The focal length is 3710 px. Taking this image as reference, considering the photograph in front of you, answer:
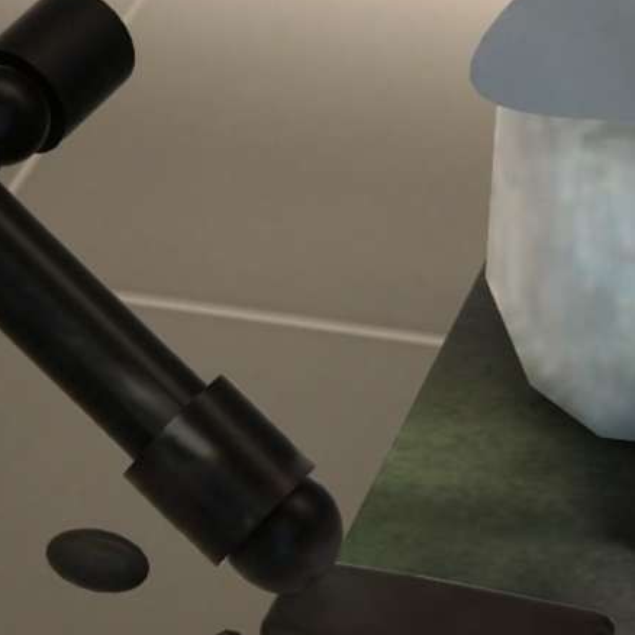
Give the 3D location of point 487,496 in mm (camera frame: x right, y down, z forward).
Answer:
(27, 29, 600)

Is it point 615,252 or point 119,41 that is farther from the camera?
point 615,252

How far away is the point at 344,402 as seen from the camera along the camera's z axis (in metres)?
2.038

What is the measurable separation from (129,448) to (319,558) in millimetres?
32

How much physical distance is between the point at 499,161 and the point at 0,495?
1358mm

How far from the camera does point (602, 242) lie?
58.7 centimetres

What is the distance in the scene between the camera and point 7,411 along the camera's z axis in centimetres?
201.8

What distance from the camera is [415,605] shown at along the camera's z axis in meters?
0.539

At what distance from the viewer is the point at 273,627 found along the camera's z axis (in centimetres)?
53.4

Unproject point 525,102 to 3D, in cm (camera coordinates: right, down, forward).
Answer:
(3.1, -3.3, 56.1)

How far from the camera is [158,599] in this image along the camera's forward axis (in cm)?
186.0

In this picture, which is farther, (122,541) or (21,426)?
(21,426)

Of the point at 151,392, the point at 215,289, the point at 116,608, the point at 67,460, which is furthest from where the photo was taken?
the point at 215,289

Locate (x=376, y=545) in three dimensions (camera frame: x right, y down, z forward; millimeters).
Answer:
(9, 36, 586)

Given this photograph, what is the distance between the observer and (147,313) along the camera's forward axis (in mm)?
2119

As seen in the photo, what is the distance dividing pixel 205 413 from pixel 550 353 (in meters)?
0.099

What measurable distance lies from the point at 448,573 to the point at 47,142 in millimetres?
95

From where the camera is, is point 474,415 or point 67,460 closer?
point 474,415

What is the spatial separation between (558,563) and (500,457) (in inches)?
1.30

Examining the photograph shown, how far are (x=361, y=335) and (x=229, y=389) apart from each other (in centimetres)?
157.2

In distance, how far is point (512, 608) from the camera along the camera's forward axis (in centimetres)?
53.9

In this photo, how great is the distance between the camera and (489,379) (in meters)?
0.634

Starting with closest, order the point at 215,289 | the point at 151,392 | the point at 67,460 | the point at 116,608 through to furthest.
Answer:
the point at 151,392
the point at 116,608
the point at 67,460
the point at 215,289
